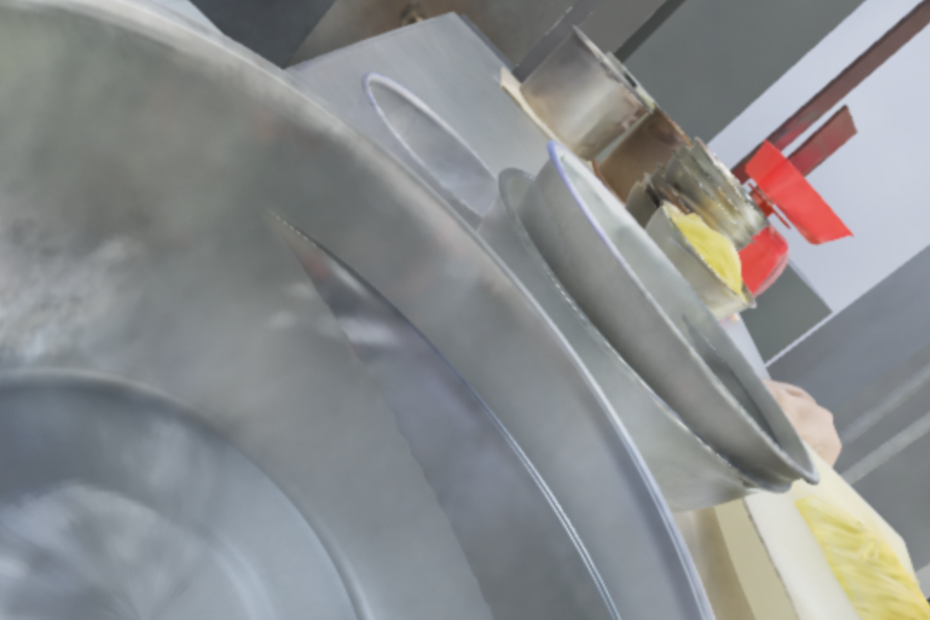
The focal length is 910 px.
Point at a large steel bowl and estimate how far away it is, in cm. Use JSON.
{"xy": [639, 322], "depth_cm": 39.5}
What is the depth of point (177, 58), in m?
0.21
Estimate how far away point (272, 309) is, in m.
0.26
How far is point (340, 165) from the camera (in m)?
0.24
